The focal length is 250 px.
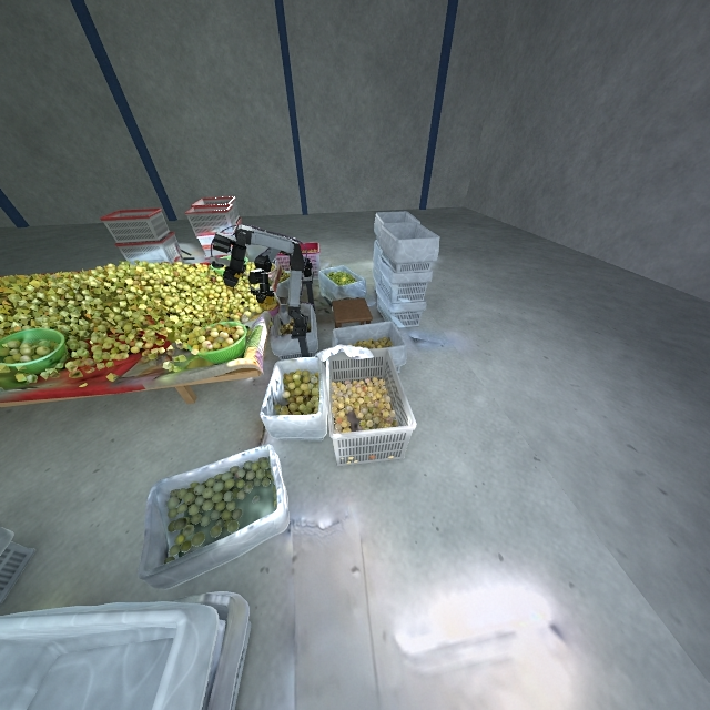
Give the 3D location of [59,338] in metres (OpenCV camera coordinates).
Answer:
(-1.477, -0.080, 1.234)

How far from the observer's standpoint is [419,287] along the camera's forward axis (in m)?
1.836

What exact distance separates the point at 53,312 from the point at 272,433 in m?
1.399

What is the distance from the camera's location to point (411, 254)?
1.633m

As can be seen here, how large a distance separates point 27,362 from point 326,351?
1305mm

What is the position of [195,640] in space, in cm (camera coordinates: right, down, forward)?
(-32.0, 57.4, 49.7)

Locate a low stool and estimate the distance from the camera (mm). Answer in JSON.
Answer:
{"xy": [347, 313], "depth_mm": 1748}

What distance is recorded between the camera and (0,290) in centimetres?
138.8

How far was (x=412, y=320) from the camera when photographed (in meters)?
2.028

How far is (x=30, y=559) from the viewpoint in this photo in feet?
3.047

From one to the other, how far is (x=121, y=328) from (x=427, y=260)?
75.60 inches

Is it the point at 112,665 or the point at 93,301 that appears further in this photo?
the point at 93,301

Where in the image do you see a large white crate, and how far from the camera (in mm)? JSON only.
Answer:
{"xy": [382, 358], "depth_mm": 1423}

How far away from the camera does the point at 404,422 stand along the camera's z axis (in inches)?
45.23

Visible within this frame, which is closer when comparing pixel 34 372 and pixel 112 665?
pixel 112 665

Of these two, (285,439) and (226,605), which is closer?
(226,605)

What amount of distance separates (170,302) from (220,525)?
1.196 meters

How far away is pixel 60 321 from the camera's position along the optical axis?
1.385 m

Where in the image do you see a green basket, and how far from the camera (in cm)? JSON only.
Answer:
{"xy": [26, 336], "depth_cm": 119.5}

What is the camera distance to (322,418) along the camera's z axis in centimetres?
116.0
